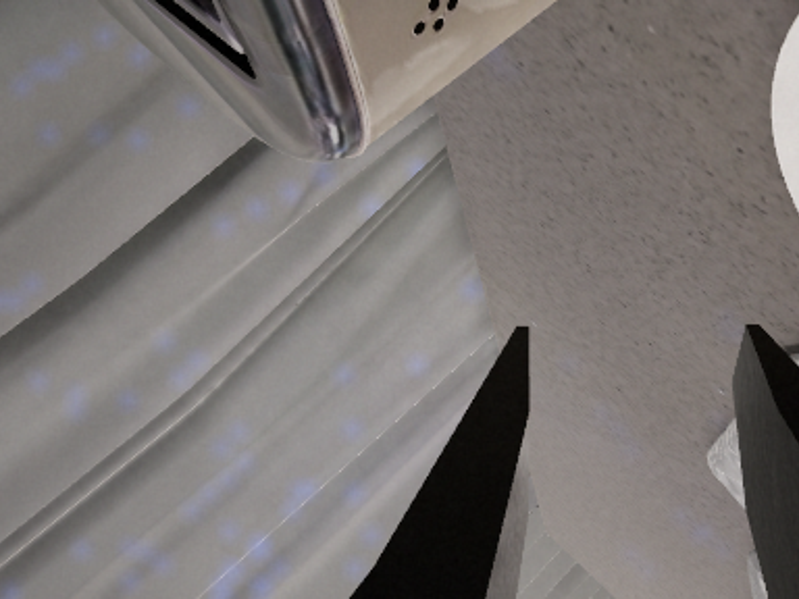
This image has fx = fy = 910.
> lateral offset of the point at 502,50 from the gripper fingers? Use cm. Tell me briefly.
Probably 2.2 centimetres to the left.
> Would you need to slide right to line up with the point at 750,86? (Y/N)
Y
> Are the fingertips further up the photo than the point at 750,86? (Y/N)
N.
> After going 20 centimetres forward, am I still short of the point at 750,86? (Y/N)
Y
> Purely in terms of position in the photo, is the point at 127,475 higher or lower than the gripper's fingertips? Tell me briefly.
The point at 127,475 is lower in the photo.
